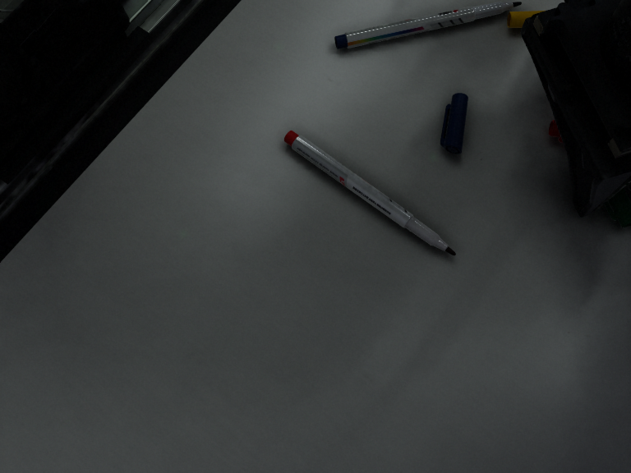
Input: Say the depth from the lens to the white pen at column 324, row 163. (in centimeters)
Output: 39.7
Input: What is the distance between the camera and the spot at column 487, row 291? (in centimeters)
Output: 37.7
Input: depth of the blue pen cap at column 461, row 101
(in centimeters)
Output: 40.5
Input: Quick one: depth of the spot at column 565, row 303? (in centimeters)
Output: 37.2
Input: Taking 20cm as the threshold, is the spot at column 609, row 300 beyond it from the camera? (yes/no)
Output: Yes
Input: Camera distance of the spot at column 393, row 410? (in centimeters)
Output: 35.8
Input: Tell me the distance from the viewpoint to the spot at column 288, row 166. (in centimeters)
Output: 40.9
